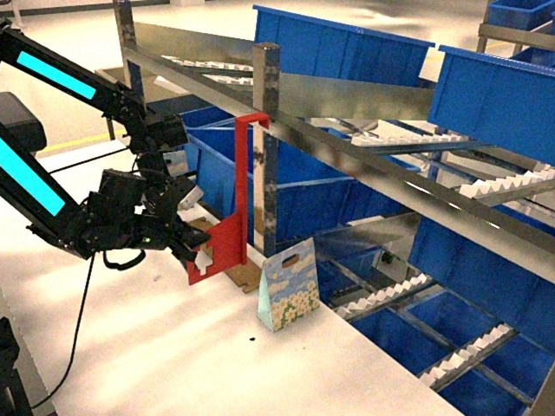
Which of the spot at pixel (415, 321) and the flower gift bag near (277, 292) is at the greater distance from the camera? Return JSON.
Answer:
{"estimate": "spot at pixel (415, 321)"}
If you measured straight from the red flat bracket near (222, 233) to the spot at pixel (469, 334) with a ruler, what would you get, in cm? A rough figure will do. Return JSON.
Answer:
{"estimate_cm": 118}
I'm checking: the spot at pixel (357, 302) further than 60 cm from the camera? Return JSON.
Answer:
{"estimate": true}
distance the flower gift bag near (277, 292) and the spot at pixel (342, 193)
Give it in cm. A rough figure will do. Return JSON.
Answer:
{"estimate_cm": 58}
